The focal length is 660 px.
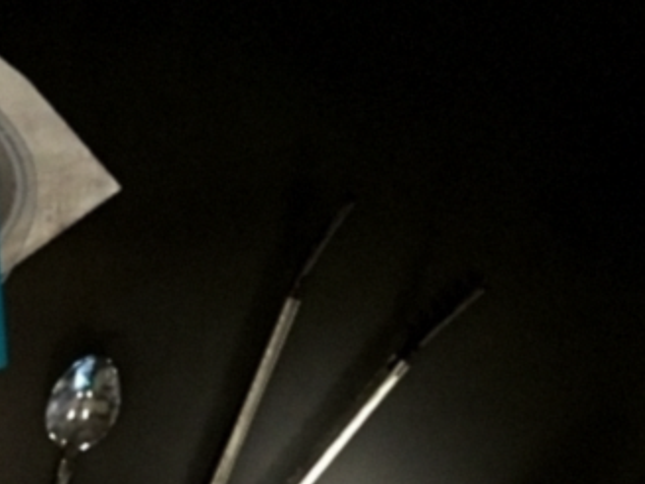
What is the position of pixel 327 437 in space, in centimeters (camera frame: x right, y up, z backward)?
(0.8, -12.5, -46.5)

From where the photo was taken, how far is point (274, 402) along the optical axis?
46.3cm

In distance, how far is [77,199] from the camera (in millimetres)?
413

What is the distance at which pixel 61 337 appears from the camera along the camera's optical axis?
16.71 inches

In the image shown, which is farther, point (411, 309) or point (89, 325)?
point (411, 309)

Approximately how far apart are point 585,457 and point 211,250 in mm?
344

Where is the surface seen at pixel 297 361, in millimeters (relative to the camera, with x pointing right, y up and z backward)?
(-12, -76, -464)

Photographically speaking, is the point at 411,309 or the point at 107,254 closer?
the point at 107,254

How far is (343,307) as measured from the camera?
0.470 m

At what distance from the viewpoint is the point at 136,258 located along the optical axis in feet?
1.413

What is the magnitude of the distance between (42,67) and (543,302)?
1.251ft

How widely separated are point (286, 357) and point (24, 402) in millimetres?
145

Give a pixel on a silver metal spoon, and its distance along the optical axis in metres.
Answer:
[73, 408], 0.428 metres

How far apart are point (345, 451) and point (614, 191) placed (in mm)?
295

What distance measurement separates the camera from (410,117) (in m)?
0.471

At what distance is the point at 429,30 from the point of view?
18.47 inches

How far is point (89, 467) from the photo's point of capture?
436 mm
